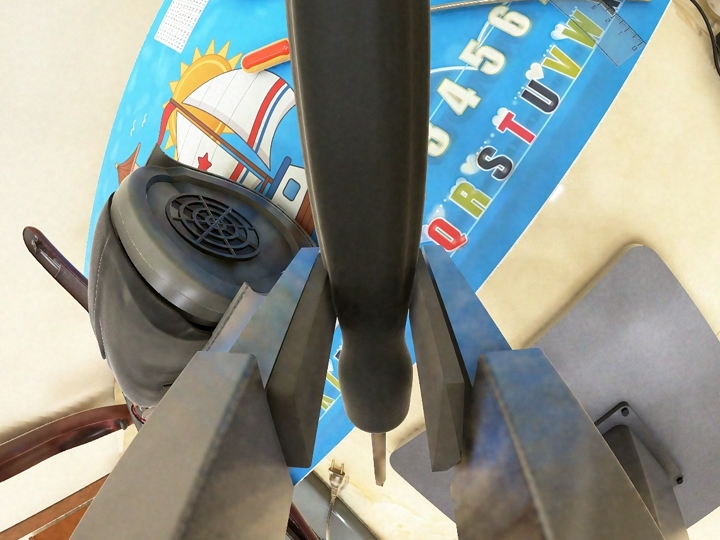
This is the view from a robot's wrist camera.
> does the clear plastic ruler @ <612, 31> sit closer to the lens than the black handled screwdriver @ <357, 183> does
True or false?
False
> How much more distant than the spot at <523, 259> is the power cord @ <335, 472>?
6.7 inches
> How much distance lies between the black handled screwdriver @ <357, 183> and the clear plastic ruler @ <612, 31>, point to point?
7.2 inches
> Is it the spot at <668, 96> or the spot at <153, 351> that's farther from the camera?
The spot at <668, 96>
